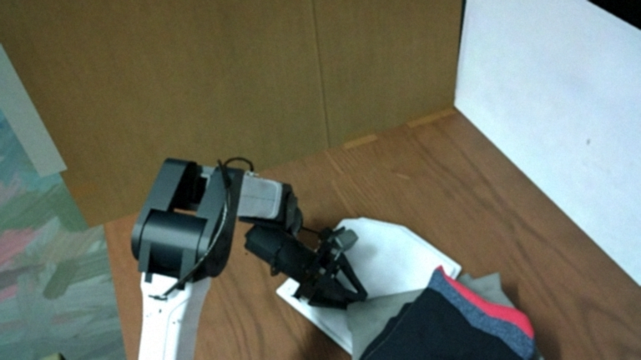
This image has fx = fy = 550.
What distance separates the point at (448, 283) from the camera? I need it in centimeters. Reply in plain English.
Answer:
It's roughly 81.5cm from the lens.
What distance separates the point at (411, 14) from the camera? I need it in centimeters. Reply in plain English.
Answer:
It's roughly 107.7cm from the lens.
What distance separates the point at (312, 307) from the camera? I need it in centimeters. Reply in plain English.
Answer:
It's roughly 90.0cm from the lens.
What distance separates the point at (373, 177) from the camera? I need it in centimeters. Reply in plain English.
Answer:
It's roughly 112.7cm from the lens.
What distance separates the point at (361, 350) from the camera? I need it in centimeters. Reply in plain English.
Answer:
It's roughly 82.0cm from the lens.
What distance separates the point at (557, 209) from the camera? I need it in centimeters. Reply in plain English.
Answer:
It's roughly 102.9cm from the lens.
